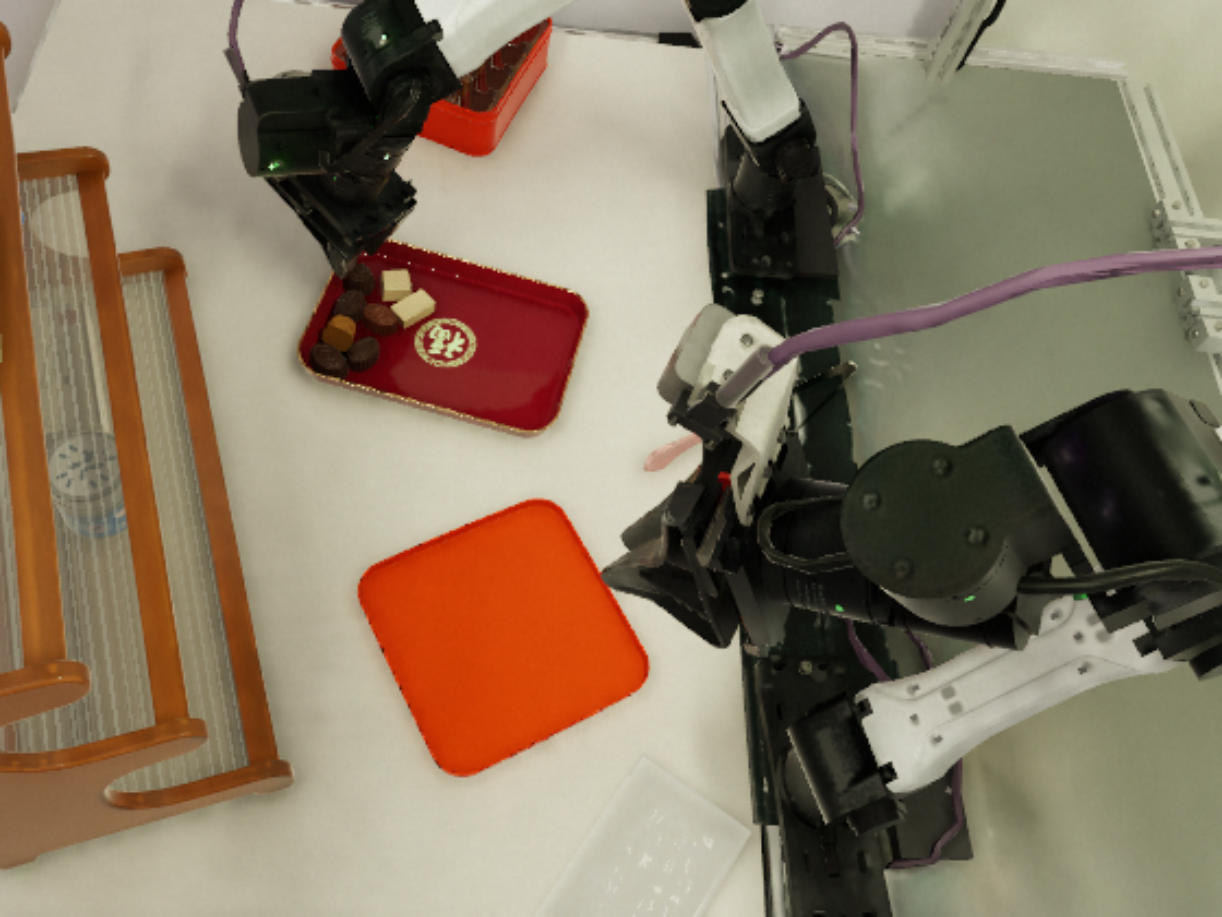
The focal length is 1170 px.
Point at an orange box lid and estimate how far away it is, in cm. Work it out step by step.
Pixel: (502, 645)
Endpoints: (451, 531), (554, 735)
Apparent size = sqrt((554 - 451)**2 + (735 - 531)**2) = 229 px
Physical size ~ 19.0 cm
Depth = focal length * physical size / apparent size = 1170 * 19.0 / 229 = 97.1 cm
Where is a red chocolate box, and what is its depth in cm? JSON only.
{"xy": [465, 125], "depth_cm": 119.0}
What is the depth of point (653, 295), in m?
1.158
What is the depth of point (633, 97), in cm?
130.7
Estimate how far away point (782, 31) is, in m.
1.415
